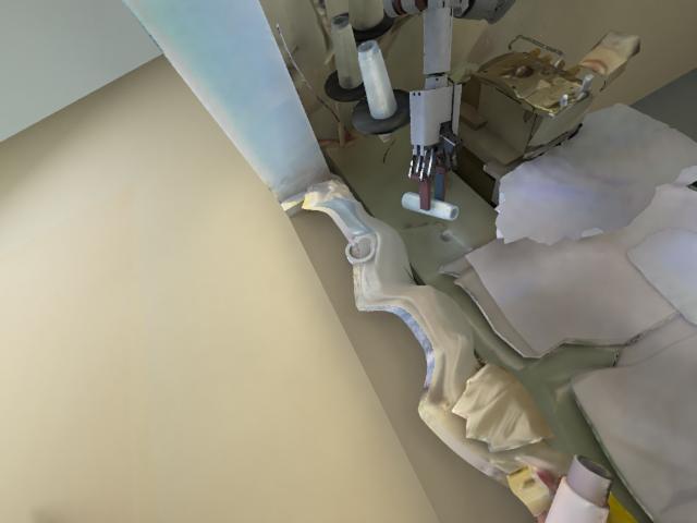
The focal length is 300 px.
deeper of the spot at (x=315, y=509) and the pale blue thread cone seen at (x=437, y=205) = The spot at (x=315, y=509).
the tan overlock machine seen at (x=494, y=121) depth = 0.627 m.
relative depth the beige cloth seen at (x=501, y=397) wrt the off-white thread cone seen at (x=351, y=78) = -0.236 m.
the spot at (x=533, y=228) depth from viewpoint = 0.509 m.
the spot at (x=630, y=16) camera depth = 1.128 m.
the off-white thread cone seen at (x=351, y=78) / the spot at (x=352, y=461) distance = 1.817 m.
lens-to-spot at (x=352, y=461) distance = 1.655 m.
